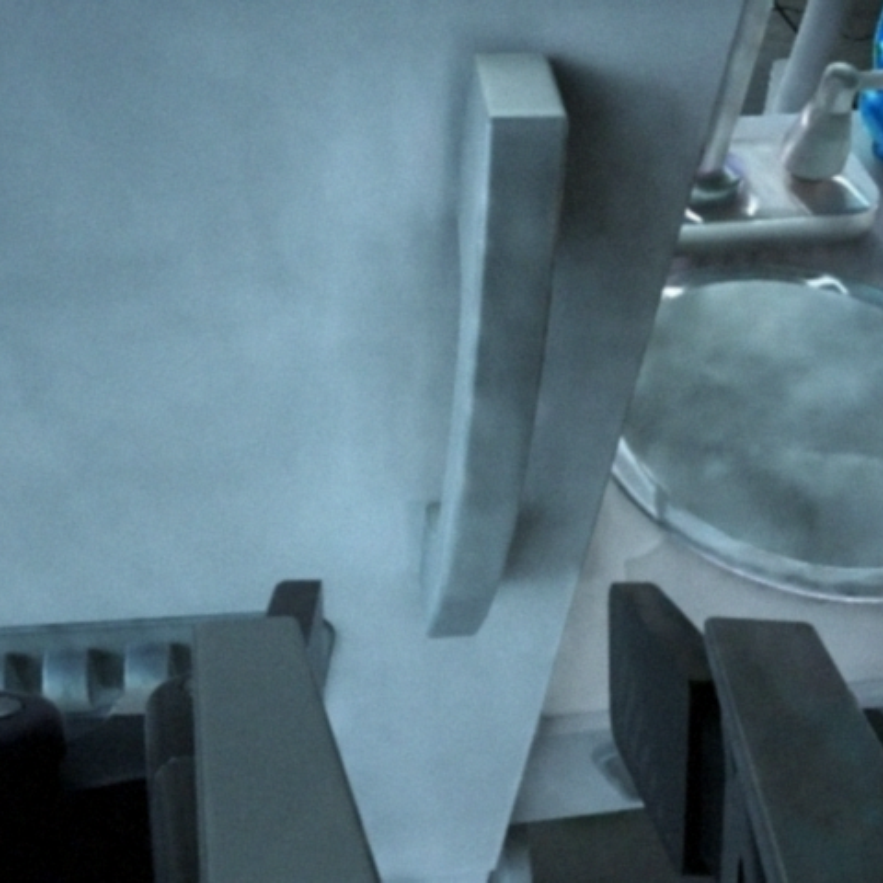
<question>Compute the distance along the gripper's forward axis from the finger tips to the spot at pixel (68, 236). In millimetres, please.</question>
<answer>27 mm</answer>
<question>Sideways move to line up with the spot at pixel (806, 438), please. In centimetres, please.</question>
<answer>right: 17 cm</answer>
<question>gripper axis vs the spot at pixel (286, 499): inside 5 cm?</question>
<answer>yep</answer>
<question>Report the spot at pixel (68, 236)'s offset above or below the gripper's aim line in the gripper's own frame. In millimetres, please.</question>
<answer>up: 56 mm</answer>
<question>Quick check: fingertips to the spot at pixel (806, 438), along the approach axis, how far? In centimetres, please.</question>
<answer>32 cm</answer>
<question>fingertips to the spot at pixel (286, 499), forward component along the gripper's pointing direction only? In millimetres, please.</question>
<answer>72 mm</answer>
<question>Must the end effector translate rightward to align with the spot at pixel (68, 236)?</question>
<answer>nope</answer>
